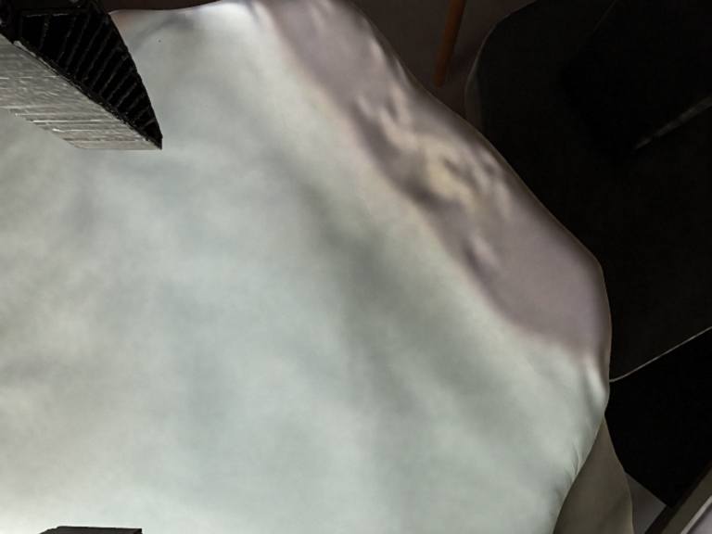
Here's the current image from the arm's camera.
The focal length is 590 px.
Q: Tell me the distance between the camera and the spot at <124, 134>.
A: about 16.2 cm
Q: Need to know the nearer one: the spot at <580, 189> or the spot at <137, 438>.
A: the spot at <137, 438>
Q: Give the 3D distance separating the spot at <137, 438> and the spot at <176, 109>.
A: about 15.5 cm
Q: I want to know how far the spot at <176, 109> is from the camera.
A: about 28.5 cm
